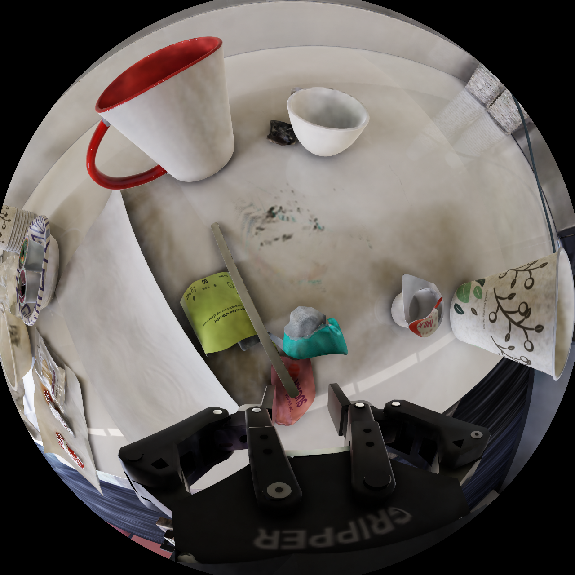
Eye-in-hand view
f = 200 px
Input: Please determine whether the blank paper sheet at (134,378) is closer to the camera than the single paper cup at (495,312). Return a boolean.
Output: False
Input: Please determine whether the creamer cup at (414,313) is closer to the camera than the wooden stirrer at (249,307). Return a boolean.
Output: False
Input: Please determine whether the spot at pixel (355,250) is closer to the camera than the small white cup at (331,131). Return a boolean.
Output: False
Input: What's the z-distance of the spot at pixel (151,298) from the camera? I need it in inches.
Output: About 5.3 in.
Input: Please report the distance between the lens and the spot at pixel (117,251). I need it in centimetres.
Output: About 14.4 cm.
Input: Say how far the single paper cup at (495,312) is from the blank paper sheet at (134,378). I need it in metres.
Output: About 0.302 m.
